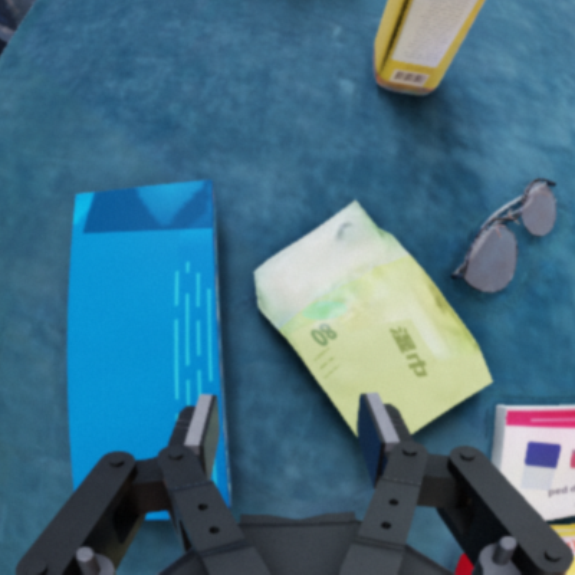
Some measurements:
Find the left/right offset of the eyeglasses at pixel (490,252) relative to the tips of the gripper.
15.4 cm to the right
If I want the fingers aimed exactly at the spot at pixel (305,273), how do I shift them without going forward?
1.5 cm to the right; 2.8 cm up
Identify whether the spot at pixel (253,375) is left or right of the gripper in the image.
left
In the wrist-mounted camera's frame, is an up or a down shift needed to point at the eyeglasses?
up
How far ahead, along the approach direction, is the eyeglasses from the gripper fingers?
13.5 cm
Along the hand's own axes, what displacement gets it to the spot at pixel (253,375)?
1.9 cm to the left; 3.8 cm down; 10.5 cm forward
